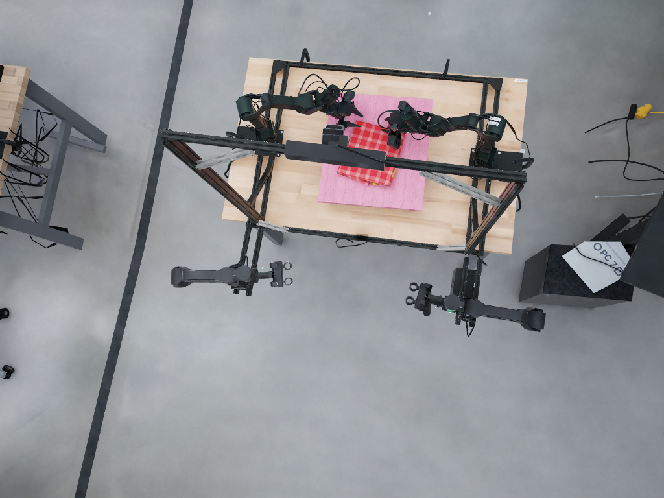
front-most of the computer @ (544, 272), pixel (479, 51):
computer @ (544, 272)
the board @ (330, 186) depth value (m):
2.39
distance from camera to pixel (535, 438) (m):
3.08
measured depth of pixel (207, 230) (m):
3.46
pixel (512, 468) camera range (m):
3.06
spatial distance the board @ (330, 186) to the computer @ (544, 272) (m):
1.10
